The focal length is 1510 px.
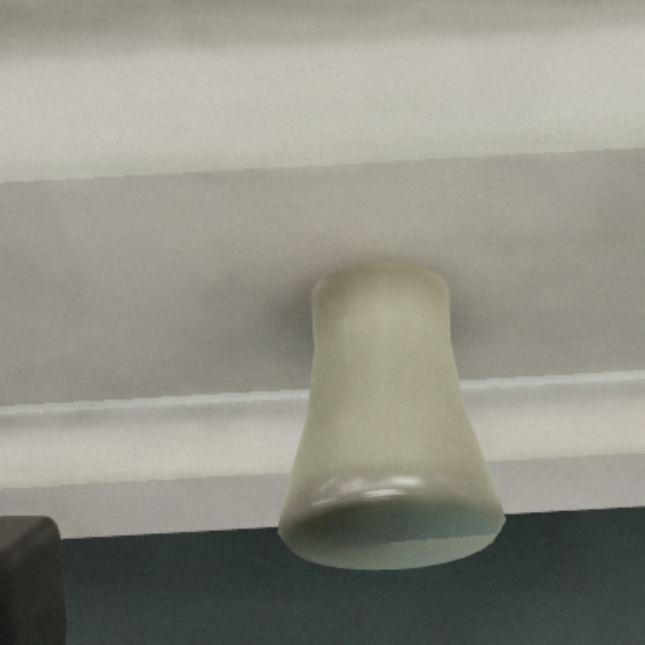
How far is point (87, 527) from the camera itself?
19.4 cm

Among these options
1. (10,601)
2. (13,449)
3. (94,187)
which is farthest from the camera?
(13,449)

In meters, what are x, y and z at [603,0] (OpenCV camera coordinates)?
(0.020, -0.023, 0.107)

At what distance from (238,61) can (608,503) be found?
0.101m

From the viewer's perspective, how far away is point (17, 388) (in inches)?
6.06

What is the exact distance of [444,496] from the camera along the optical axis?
12.0cm

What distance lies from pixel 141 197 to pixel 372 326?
0.023 meters

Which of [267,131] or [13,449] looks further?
[13,449]

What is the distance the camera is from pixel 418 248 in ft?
0.426

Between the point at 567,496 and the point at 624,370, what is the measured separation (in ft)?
0.128

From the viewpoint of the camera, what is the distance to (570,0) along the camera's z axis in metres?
0.107

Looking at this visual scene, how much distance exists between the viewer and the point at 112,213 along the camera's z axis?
123 millimetres

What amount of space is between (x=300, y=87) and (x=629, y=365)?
57mm

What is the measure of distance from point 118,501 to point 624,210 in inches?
3.33

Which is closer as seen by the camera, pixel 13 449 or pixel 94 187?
pixel 94 187

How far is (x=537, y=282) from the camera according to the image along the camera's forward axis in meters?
0.136

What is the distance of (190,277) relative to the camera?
13.3 centimetres

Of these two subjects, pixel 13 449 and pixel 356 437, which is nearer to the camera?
pixel 356 437

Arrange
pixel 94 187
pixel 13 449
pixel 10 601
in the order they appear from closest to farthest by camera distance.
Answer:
pixel 10 601 < pixel 94 187 < pixel 13 449

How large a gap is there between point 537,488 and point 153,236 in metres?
0.078

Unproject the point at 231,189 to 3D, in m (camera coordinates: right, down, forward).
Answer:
(-0.007, -0.011, 0.120)

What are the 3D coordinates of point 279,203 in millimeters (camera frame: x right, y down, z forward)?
(-3, -10, 122)

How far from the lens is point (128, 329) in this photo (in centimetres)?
14.3
